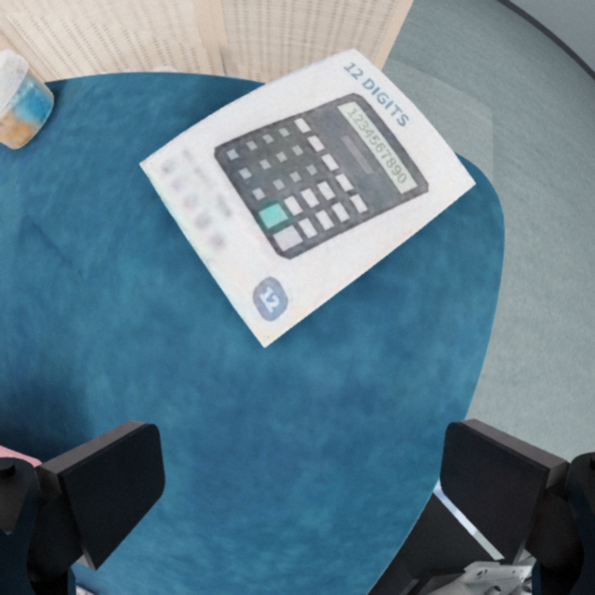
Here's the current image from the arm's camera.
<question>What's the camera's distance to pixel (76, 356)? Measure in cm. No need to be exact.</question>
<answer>16</answer>
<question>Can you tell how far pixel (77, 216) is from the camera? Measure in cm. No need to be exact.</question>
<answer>16</answer>
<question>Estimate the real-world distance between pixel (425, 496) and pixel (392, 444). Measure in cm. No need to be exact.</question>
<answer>6</answer>
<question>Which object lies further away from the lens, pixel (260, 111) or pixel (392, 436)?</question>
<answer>pixel (392, 436)</answer>
